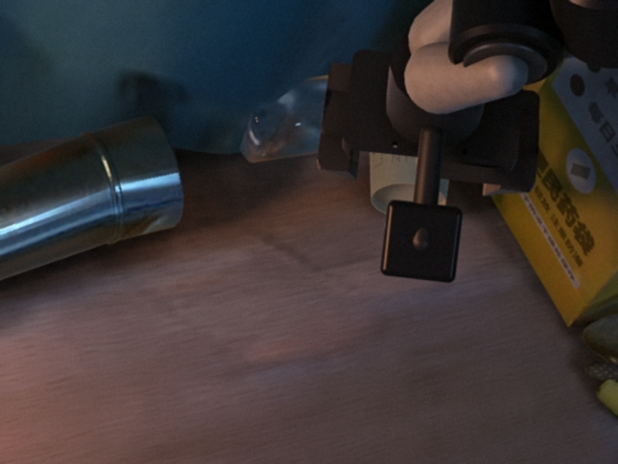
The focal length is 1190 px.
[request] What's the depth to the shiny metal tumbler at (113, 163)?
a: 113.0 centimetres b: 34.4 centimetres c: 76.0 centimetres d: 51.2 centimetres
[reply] c
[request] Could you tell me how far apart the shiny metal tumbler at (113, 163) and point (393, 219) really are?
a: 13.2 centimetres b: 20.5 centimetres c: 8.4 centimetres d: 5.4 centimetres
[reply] b
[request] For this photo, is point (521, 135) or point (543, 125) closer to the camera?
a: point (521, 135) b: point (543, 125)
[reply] a
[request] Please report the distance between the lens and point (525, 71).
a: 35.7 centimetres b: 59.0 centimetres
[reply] b
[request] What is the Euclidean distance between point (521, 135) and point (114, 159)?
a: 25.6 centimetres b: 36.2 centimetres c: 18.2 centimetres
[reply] a
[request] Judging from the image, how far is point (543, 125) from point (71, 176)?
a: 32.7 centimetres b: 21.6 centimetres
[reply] a
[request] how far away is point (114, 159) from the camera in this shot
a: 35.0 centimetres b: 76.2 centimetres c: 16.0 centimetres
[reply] b
